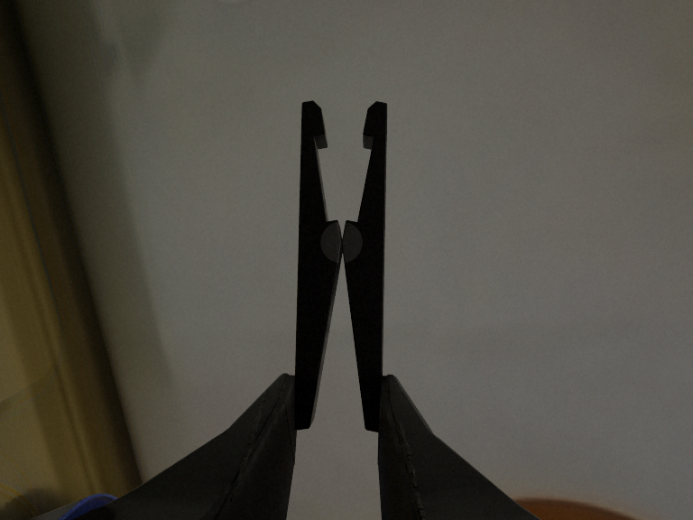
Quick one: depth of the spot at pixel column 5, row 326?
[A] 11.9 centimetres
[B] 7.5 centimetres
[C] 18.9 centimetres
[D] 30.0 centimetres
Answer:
[D] 30.0 centimetres
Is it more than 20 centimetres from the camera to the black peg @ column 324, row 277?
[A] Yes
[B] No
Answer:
[B] No
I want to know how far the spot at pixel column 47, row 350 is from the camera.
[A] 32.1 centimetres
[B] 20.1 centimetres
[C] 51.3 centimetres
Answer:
[A] 32.1 centimetres
